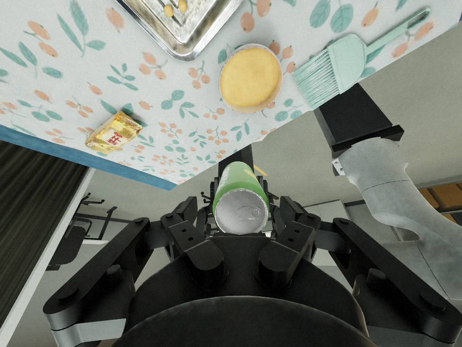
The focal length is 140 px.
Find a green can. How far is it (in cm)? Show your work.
Position in the image: (244, 201)
Endpoints: (214, 198), (267, 198)
Size in pixels = 267 - 214 = 53 px
Physical size: about 5.1 cm
Distance from the camera = focal length * physical size / size in pixels = 140 * 5.1 / 53 = 13.5 cm
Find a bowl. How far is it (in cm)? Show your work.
Position in the image: (255, 79)
Endpoints: (228, 57), (272, 101)
Size in pixels = sqrt((272 - 228)^2 + (101 - 57)^2) = 62 px
Physical size: about 11.7 cm
Distance from the camera = focal length * physical size / size in pixels = 140 * 11.7 / 62 = 26.4 cm
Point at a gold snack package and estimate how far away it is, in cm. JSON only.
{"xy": [119, 133], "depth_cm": 37.9}
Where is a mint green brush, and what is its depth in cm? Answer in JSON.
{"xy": [314, 84], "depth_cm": 31.2}
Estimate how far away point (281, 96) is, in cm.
34.4
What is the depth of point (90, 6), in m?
0.218
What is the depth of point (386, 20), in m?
0.234
